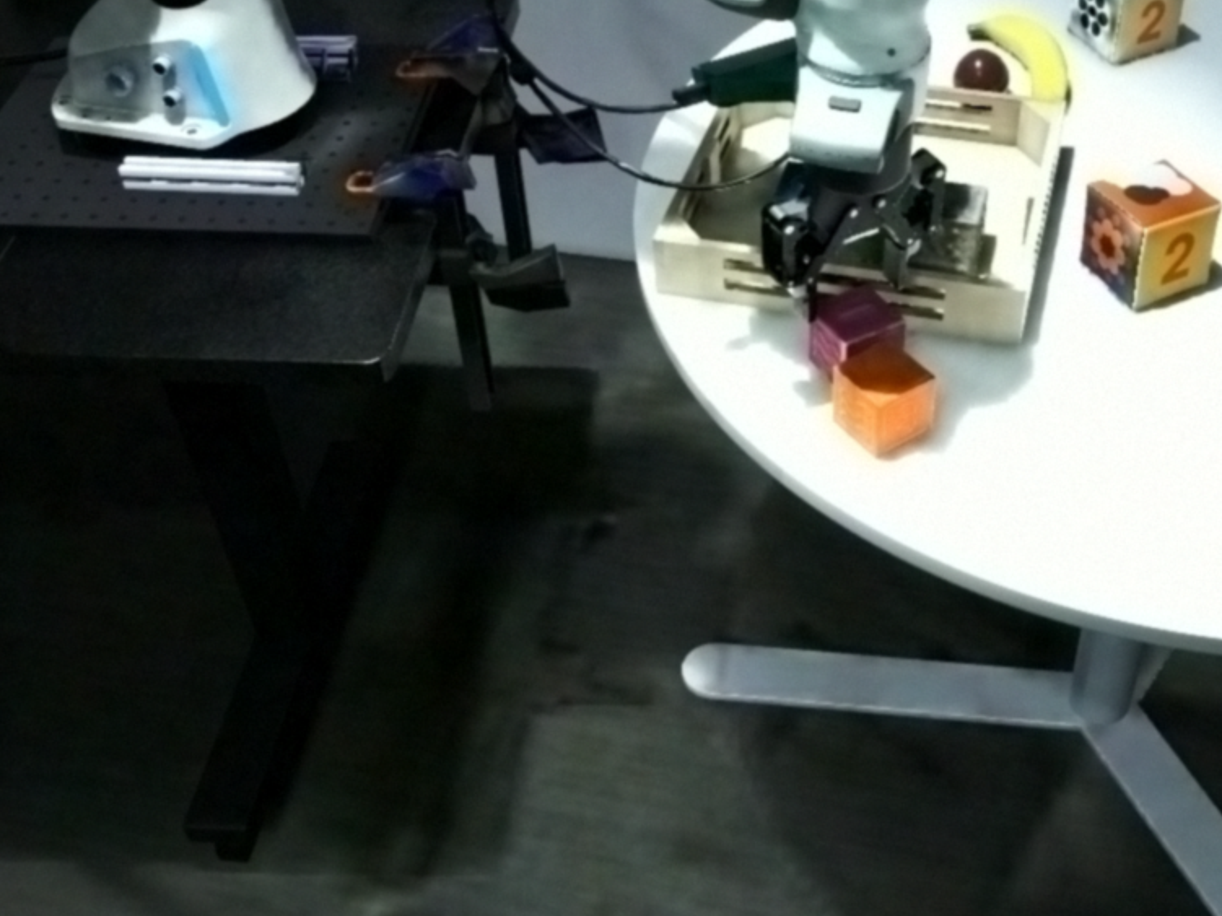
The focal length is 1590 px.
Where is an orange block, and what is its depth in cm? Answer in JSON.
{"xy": [890, 379], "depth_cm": 113.2}
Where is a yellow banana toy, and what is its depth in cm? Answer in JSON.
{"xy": [1021, 33], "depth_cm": 152.2}
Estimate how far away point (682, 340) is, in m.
1.249
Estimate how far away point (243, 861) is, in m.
1.738
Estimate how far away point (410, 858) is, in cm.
175.0
